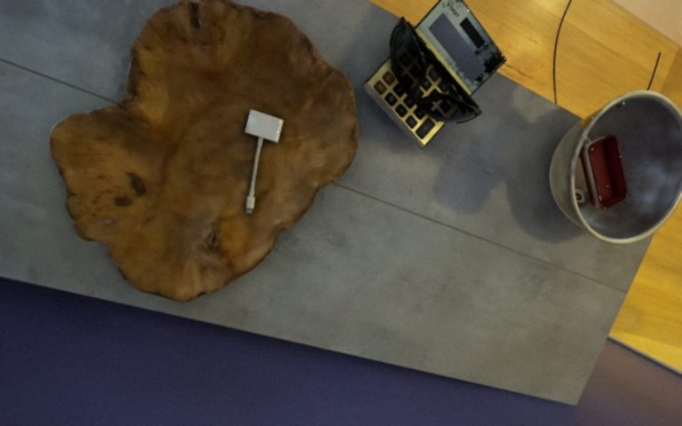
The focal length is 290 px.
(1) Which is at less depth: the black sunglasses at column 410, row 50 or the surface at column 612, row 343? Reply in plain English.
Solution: The black sunglasses at column 410, row 50 is closer.
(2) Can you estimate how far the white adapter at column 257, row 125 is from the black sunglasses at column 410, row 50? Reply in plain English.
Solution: It's about 18.0 centimeters.
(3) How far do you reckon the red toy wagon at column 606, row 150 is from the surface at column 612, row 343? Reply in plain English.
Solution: Estimated: 116.2 centimeters.
